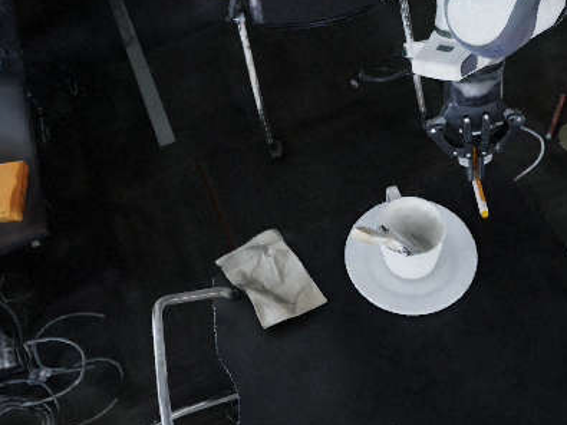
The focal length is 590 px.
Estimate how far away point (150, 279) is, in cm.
172.8
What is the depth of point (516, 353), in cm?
77.5
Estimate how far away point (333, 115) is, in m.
1.996
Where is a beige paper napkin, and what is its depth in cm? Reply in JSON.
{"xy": [277, 287], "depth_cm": 87.5}
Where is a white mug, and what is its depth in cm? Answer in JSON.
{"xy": [419, 220], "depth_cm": 86.1}
